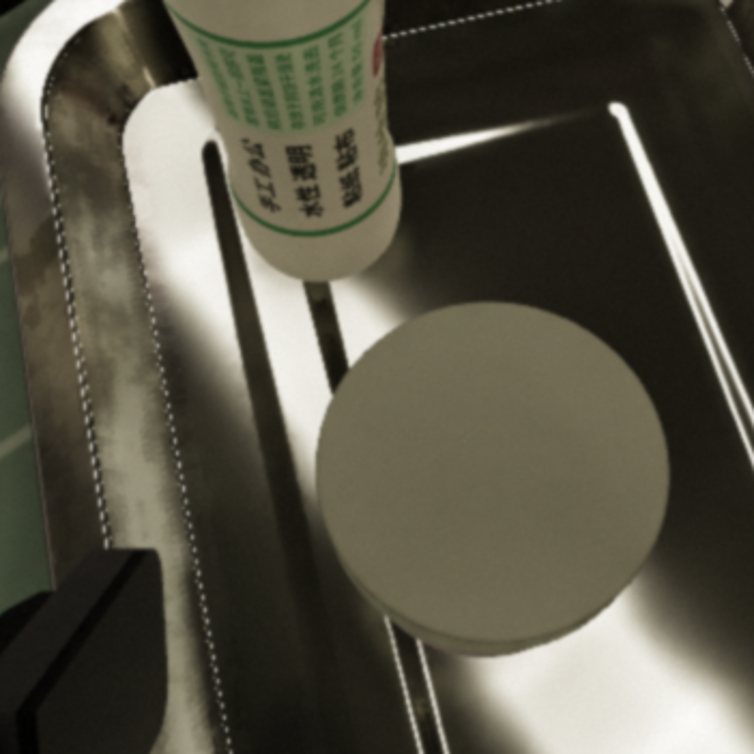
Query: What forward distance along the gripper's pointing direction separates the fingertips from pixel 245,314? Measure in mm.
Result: 99 mm.
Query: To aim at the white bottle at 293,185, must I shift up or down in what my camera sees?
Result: Up.
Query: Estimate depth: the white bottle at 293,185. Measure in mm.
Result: 182 mm.
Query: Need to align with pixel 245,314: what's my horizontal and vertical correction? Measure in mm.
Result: Left: 46 mm, then up: 19 mm.
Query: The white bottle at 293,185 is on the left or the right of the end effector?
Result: Left.
